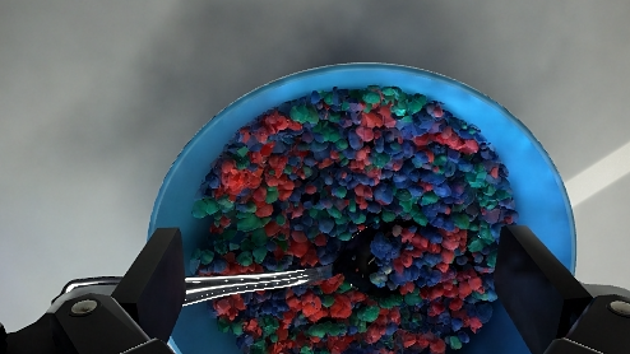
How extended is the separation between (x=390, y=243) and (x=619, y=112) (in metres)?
0.130

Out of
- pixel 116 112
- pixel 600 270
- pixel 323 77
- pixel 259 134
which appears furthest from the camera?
pixel 600 270

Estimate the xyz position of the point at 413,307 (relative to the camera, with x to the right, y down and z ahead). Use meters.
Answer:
(0.052, 0.068, 0.271)

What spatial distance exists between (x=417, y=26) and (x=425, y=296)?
12.9 cm

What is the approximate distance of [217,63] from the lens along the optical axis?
0.252 metres

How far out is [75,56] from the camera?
0.252 m

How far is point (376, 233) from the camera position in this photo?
250mm

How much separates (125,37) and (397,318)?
18.9 centimetres

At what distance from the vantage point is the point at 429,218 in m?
0.244

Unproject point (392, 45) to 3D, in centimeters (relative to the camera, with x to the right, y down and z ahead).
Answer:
(3.6, -6.2, 24.7)

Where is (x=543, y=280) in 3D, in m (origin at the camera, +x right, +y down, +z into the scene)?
(0.050, 0.023, 0.113)

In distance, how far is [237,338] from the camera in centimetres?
25.6

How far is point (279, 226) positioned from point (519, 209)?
110mm

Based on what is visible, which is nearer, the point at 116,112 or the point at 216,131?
the point at 216,131

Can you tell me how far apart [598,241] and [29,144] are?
0.991 feet

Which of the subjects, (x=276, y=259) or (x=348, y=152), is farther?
(x=276, y=259)

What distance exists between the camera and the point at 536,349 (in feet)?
0.382

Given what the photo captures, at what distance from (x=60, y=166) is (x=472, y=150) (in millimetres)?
204

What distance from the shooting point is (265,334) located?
0.844ft

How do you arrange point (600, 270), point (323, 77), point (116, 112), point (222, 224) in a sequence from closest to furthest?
point (323, 77) → point (222, 224) → point (116, 112) → point (600, 270)

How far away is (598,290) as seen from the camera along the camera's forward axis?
111 mm

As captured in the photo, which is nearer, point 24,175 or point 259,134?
point 259,134

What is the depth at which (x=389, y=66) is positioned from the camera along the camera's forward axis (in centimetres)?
18.4
